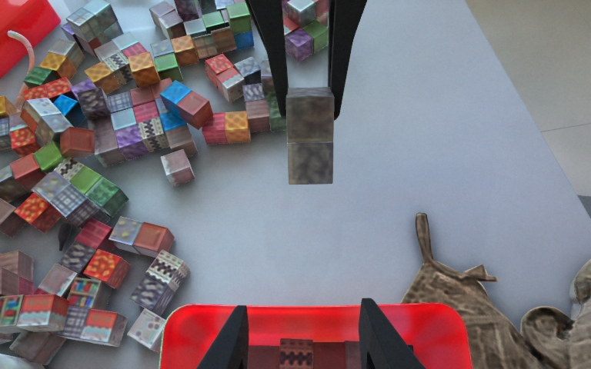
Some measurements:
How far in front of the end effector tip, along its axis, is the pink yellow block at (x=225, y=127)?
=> about 9.6 in
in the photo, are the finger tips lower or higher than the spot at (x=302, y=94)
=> lower
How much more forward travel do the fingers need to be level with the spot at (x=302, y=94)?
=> about 3.2 in
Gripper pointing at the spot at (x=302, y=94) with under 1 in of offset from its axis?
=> nope
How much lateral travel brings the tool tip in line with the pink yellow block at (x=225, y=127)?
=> left by 2.5 in
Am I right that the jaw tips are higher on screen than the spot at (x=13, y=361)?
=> yep
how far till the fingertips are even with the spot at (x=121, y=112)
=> about 10.2 in
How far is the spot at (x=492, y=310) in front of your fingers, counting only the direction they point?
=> about 4.4 in
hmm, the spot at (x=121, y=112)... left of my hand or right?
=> left
